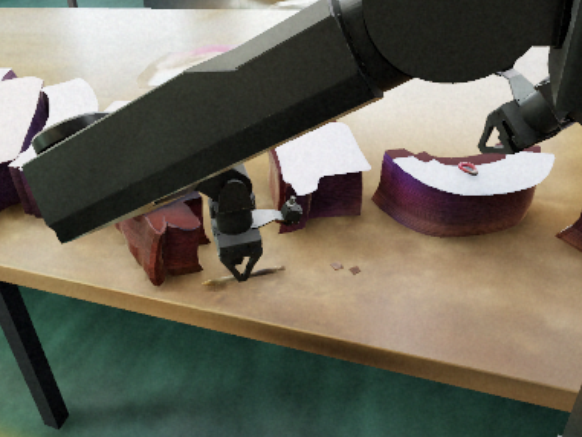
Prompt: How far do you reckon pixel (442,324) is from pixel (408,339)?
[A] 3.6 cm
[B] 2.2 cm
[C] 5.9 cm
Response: C

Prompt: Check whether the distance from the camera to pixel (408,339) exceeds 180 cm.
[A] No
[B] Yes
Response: A

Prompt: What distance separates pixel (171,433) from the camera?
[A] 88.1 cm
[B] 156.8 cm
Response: B

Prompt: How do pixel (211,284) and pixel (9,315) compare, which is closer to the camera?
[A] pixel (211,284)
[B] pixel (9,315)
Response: A

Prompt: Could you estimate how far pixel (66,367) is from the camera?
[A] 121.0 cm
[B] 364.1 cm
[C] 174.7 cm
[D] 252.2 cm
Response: C

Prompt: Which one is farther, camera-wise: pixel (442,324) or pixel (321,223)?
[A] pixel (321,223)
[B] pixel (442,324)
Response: A

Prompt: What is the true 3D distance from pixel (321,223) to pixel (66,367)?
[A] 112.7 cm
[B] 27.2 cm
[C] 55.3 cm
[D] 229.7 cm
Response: A

